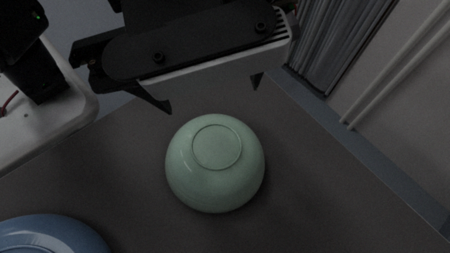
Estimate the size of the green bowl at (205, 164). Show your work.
Physical size ≈ 12.3 cm
Opposite edges: (215, 113), (215, 213)
Apparent size = 213 - 113 = 100 px
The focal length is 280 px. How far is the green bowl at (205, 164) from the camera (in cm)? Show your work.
Depth = focal length · physical size / apparent size = 280 · 12.3 / 100 = 34.4 cm
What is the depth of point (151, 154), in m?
0.384
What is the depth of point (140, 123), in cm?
40.6
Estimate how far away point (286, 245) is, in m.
0.336
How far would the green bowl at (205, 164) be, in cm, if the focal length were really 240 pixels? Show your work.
Depth = focal length · physical size / apparent size = 240 · 12.3 / 100 = 29.5 cm
